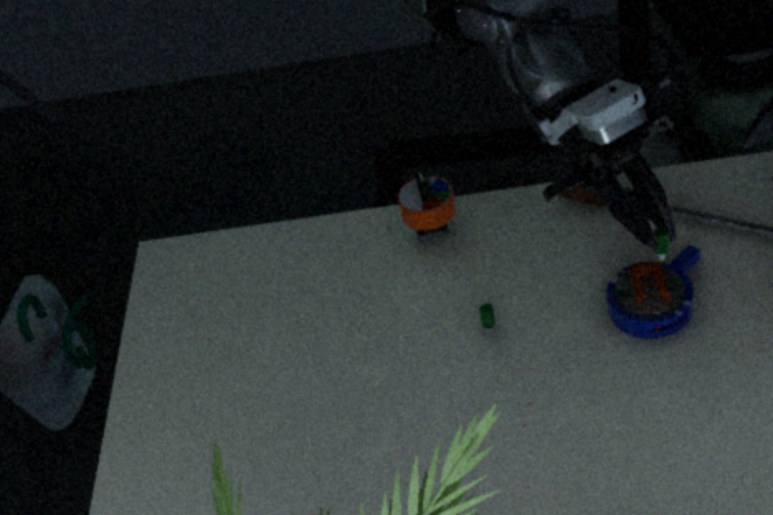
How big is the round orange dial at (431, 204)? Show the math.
Physical span ≈ 4.8 cm
Opposite edges: (401, 212), (454, 199)
Span in the image = √((454 − 401)² + (212 − 199)²) = 55 px
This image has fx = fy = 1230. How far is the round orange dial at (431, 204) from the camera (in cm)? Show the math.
Depth = focal length × physical span / span in the image = 1230 × 4.8 / 55 = 107.3 cm
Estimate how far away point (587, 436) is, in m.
0.946
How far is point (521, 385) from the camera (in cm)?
99.5
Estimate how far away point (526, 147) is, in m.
2.241
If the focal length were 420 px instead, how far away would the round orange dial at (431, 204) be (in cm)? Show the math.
Depth = focal length × physical span / span in the image = 420 × 4.8 / 55 = 36.7 cm
